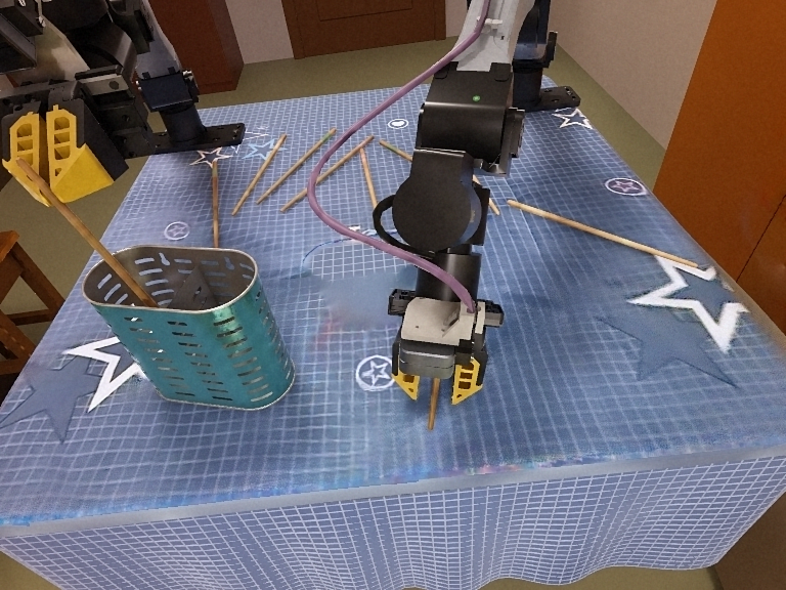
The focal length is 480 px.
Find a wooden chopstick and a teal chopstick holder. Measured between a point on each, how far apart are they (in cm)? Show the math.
Wooden chopstick: at (107, 256), depth ≈ 38.4 cm
Teal chopstick holder: at (241, 370), depth ≈ 43.4 cm
Offset in the image plane ≈ 13.3 cm
Depth offset = 43.4 − 38.4 = 5.0 cm
Straight-line distance = √(offset in the image plane² + depth offset²) = √(13.3² + 5.0²) = 14.2 cm
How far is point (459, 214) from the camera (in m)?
0.333
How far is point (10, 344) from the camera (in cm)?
125.7
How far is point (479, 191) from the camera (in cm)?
40.4
